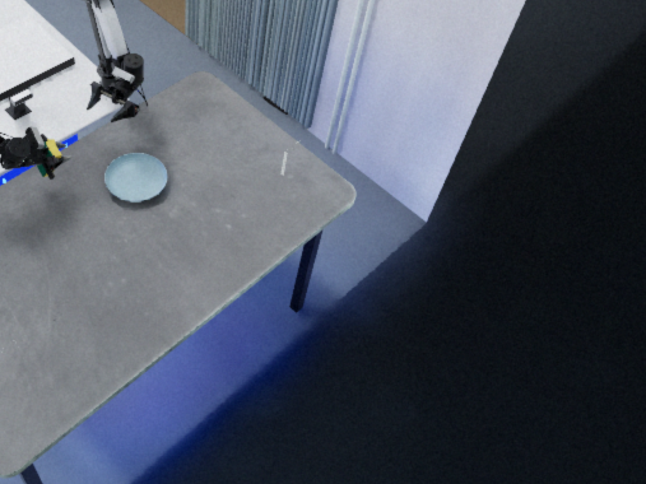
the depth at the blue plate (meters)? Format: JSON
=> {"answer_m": 2.40}
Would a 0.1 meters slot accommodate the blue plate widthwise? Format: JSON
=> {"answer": false}
